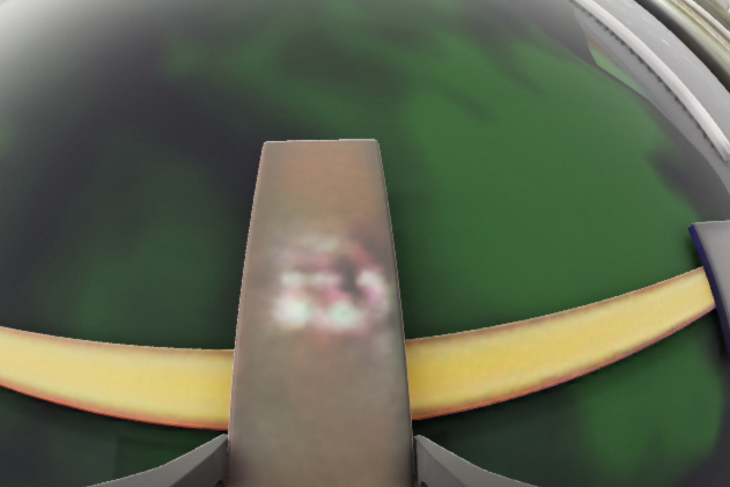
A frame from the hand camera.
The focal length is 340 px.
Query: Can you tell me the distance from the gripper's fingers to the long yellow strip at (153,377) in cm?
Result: 7.7
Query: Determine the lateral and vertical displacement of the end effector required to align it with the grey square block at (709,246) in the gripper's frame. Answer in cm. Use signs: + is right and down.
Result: [+27.8, -4.7]
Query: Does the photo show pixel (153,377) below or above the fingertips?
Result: above
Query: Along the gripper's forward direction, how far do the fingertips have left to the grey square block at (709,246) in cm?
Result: 5.0
